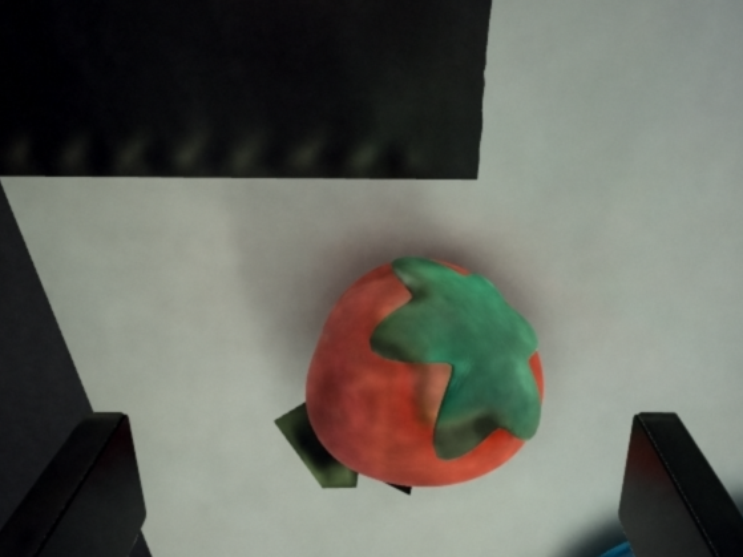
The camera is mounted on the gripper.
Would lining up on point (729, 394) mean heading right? Yes.
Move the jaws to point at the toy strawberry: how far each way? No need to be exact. Right 0.01m, up 0.01m.
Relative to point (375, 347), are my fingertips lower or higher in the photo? Lower.
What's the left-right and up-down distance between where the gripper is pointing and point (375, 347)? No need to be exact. Left 0.00m, up 0.01m.
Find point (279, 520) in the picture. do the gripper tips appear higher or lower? Higher.
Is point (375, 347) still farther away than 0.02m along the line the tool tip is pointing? No.
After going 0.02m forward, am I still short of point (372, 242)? Yes.
